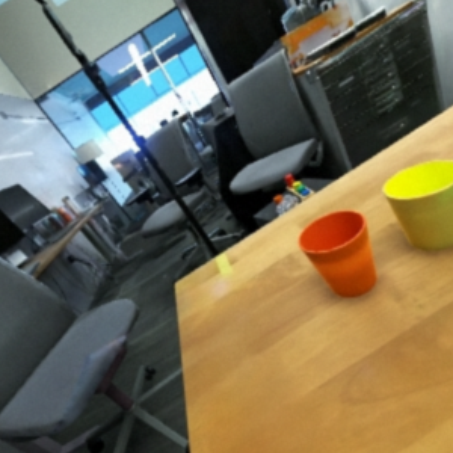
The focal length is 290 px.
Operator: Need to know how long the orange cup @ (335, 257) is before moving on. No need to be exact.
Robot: Approx. 10 centimeters.
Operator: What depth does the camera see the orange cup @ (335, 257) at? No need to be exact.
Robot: Approx. 30 centimeters.
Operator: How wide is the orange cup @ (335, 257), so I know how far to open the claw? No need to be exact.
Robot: Approx. 6 centimeters.
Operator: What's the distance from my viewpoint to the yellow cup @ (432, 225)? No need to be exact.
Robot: Approx. 31 centimeters.
